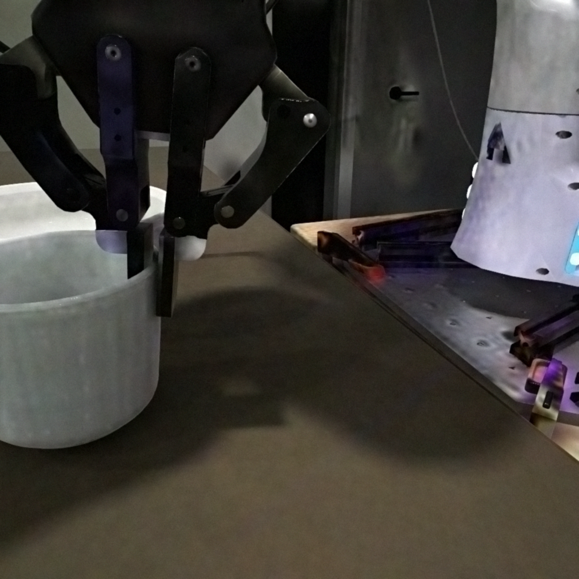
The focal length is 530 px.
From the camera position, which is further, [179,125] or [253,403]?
[253,403]

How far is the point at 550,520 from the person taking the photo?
0.668ft

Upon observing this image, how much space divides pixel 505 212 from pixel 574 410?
189 mm

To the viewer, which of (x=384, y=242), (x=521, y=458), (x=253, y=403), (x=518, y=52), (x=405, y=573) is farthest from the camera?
(x=384, y=242)

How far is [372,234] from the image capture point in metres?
0.67

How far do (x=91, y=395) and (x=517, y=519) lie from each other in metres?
0.17

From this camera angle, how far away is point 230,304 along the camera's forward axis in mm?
383

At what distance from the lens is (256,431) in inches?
9.85

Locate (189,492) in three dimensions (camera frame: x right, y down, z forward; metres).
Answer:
(-0.040, 0.081, 0.214)

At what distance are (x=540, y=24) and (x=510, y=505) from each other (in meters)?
0.38

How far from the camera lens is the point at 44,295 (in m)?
0.27

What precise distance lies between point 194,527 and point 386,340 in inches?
7.02

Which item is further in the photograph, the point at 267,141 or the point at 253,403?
the point at 253,403

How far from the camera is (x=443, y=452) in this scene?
0.24m

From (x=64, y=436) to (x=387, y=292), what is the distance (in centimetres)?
39.7

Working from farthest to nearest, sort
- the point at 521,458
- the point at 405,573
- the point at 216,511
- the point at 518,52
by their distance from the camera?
1. the point at 518,52
2. the point at 521,458
3. the point at 216,511
4. the point at 405,573

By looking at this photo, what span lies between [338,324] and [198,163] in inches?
7.35

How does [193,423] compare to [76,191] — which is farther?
[193,423]

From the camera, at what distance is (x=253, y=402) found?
0.891 feet

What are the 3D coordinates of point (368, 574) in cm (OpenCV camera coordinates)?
(2.7, 9.6, 18.1)

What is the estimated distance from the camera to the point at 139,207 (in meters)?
0.21

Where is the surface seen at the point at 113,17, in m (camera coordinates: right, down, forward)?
(-0.060, -0.093, 0.181)

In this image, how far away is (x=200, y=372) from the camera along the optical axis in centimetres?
29.7
